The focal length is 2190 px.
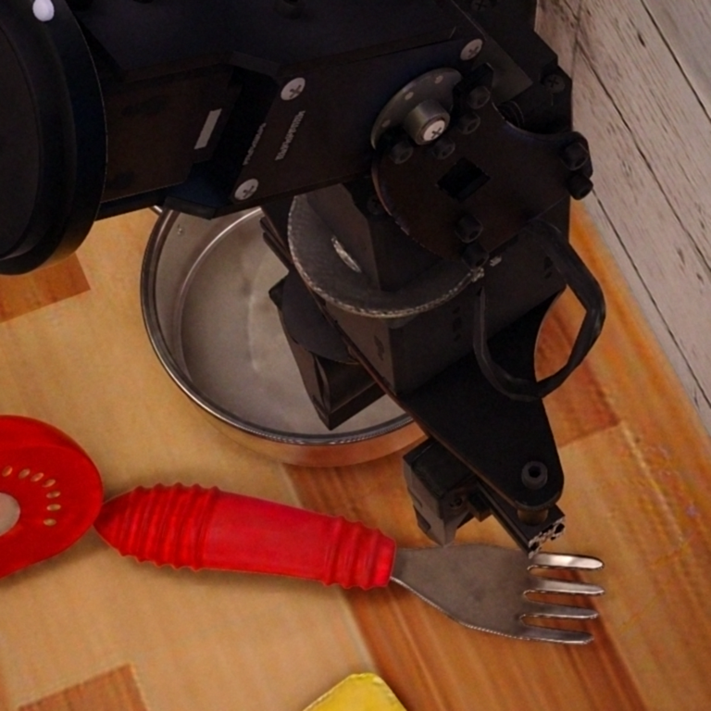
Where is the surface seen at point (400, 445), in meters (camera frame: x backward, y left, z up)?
(-0.602, -0.012, -0.025)

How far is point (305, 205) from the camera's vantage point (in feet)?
1.429

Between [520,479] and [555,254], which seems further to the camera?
[520,479]

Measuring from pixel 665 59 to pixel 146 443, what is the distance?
0.184 m

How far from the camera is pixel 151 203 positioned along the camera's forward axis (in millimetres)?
352

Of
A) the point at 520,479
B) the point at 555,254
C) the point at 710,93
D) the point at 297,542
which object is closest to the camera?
the point at 555,254

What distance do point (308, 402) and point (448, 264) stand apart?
7.60 inches

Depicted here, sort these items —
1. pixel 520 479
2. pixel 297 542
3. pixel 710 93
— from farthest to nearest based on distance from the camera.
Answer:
pixel 297 542
pixel 710 93
pixel 520 479

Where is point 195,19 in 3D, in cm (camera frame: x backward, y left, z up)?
(-33.4, 2.4, 5.1)

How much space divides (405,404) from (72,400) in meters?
0.178

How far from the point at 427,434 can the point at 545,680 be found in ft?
0.383

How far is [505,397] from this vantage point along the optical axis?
46.5cm

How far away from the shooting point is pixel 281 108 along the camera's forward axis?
344 mm

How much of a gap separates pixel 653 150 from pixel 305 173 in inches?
8.49

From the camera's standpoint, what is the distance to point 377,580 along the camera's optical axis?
0.582 meters

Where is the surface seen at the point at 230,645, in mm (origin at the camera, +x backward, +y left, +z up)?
(-586, 33, -77)

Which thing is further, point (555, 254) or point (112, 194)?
point (555, 254)

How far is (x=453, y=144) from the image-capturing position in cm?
37.4

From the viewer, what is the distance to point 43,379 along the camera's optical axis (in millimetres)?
622

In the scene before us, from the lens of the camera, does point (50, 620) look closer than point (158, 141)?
No

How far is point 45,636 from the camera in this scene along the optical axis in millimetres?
588

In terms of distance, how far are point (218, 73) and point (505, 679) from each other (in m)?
0.284

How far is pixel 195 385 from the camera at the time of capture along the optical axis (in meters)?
0.618
